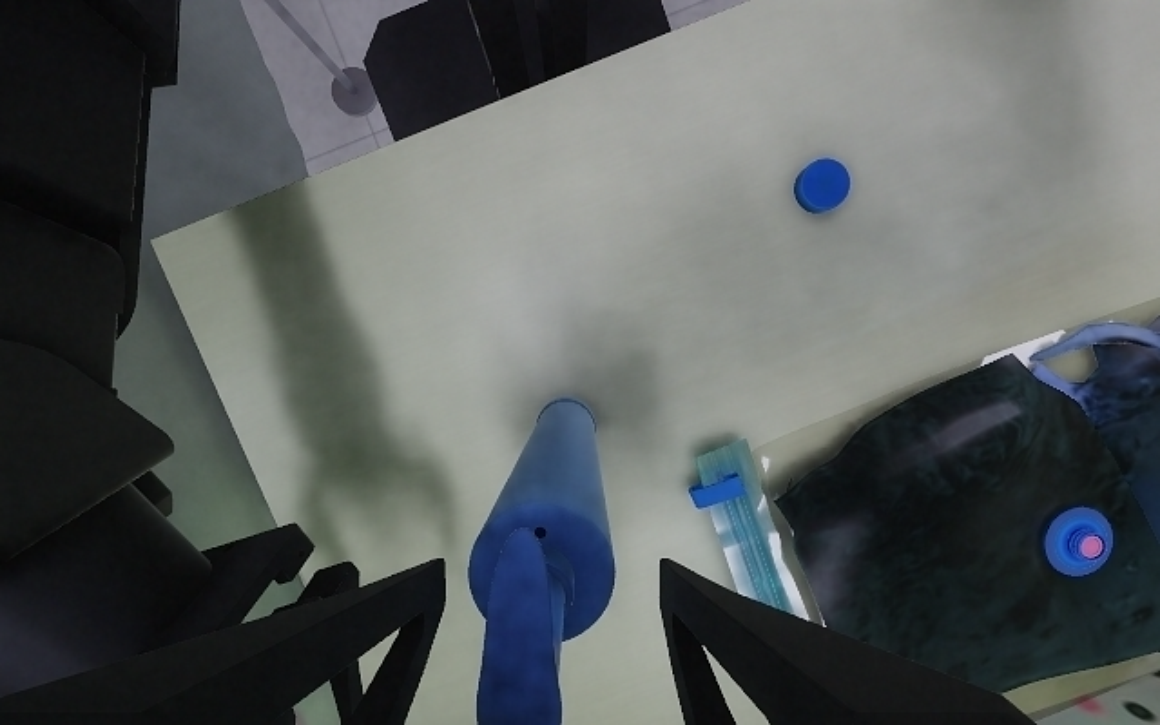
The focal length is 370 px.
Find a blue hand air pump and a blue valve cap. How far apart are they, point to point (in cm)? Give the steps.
Blue hand air pump: at (555, 544), depth ≈ 9.8 cm
Blue valve cap: at (829, 178), depth ≈ 26.3 cm
Gap across the image ≈ 25.9 cm
Depth gap = 26.3 − 9.8 = 16.5 cm
Distance = √(gap across the image² + depth gap²) = √(25.9² + 16.5²) = 30.7 cm
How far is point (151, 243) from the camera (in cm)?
28.5
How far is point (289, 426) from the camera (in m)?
0.284
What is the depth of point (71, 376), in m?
0.110
